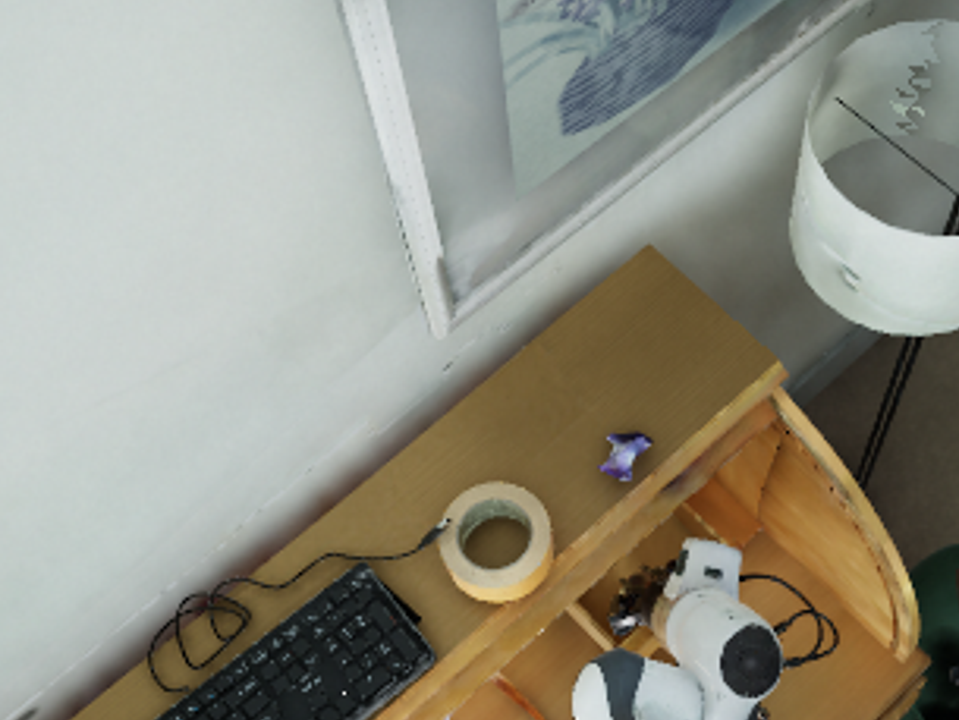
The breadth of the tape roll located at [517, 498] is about 0.12 m.
